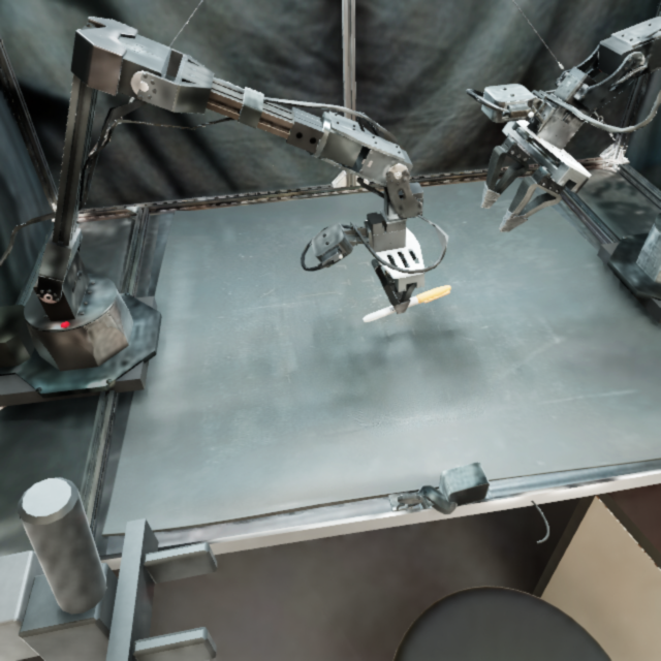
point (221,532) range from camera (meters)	0.63
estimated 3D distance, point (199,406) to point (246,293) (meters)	0.25
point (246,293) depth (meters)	0.95
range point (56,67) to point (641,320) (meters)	1.07
